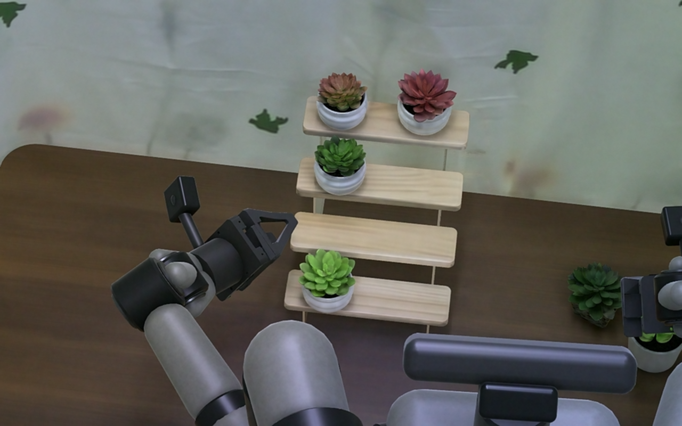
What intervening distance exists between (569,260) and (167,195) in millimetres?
539

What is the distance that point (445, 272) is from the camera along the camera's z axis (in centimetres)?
236.1

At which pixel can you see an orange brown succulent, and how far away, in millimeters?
(338,114), 2216 millimeters

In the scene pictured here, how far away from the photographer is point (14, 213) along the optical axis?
2.406 m

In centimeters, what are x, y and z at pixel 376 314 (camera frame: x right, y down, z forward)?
(4.3, 12.2, 225.5)

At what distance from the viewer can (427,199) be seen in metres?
2.247

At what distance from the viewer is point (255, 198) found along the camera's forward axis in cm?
242.8

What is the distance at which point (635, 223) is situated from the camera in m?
2.413

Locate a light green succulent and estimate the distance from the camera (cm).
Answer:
(321, 294), 221.3 cm

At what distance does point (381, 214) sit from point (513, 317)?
22.5cm

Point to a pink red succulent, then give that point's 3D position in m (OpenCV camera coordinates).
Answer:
[421,104], at (0.096, -0.129, 2.226)

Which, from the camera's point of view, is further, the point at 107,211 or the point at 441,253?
the point at 107,211

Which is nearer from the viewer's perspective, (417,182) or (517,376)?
(517,376)

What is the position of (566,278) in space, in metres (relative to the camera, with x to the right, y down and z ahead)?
(0.283, 0.082, 2.359)

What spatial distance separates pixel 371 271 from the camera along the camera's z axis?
2360mm

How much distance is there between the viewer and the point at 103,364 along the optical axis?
2269 millimetres

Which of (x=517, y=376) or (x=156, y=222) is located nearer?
(x=517, y=376)

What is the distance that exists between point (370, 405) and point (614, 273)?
1.119 ft

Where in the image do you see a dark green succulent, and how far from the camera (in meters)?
(587, 303), 2.273 meters

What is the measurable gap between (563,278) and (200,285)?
1.760ft

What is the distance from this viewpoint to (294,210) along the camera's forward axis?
2.417m
